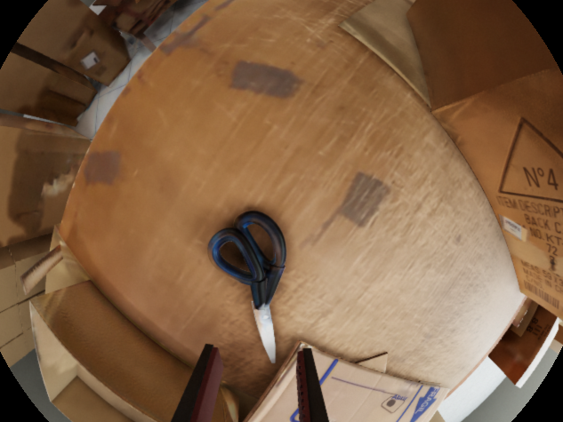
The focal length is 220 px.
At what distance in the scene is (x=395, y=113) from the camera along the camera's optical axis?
0.197 meters

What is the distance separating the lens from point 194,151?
20.1 centimetres

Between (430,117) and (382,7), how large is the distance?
0.558ft

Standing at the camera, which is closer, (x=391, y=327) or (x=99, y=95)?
(x=391, y=327)

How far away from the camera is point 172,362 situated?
0.214m

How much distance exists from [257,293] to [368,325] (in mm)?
146

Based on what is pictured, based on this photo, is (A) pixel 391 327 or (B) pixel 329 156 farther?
(A) pixel 391 327

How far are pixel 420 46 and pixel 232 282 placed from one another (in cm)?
35.8

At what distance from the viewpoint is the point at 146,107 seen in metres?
0.194

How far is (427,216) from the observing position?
210 mm

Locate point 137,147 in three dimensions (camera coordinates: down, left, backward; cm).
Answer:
(-7.1, 16.2, -19.9)

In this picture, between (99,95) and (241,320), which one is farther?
(99,95)

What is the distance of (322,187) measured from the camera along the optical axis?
0.675 feet

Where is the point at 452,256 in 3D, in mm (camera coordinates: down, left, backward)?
(59, -222, -216)

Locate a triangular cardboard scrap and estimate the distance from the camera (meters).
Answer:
(378, 364), 0.227 meters

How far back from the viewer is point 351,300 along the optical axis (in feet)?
0.719

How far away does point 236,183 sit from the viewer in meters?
0.205

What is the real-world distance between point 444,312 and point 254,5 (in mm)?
484
